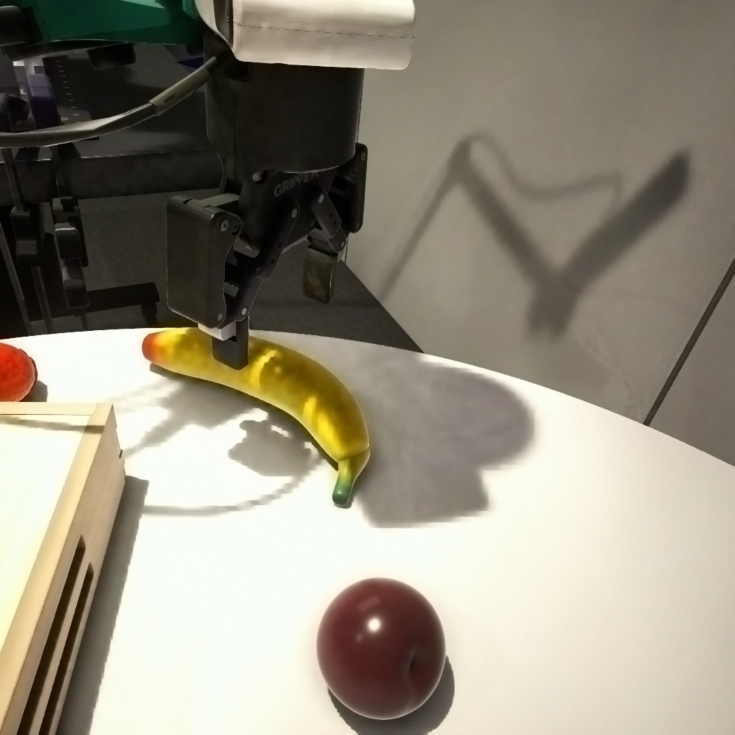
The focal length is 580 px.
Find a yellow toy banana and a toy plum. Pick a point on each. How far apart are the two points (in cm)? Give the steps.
Yellow toy banana: pixel (288, 378), depth ≈ 35.8 cm
Toy plum: pixel (377, 629), depth ≈ 22.7 cm
Offset in the image plane ≈ 10.9 cm
Depth offset = 35.8 - 22.7 = 13.1 cm
Total distance = sqrt(offset in the image plane^2 + depth offset^2) = sqrt(10.9^2 + 13.1^2) = 17.0 cm
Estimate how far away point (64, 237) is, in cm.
45.0
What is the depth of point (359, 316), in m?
1.83
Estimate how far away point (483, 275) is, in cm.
138.3
